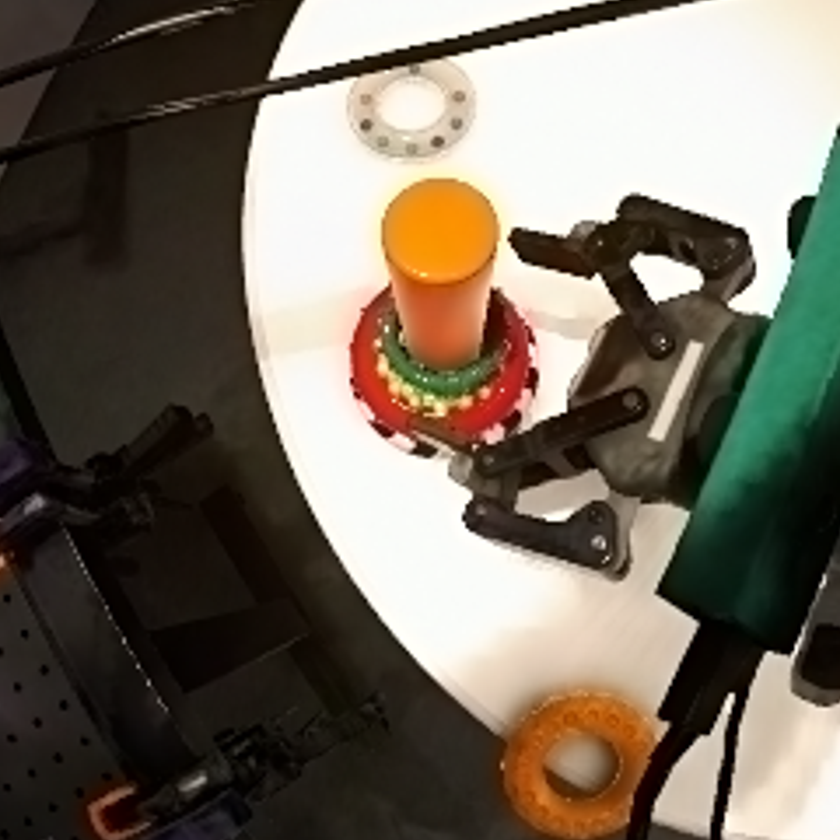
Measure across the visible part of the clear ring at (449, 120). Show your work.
True size ≈ 8.0 cm
Opposite edges: (350, 125), (475, 100)
Size in pixels = √((475 − 350)² + (125 − 100)²) = 127 px
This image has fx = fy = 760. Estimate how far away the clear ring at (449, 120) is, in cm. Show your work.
Distance = focal length × true size / size in pixels = 760 × 8.0 / 127 = 47.9 cm
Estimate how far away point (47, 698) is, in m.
0.378
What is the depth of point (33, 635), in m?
0.386
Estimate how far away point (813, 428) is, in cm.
15.0
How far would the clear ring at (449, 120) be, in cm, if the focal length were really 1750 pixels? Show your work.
Distance = focal length × true size / size in pixels = 1750 × 8.0 / 127 = 110.2 cm
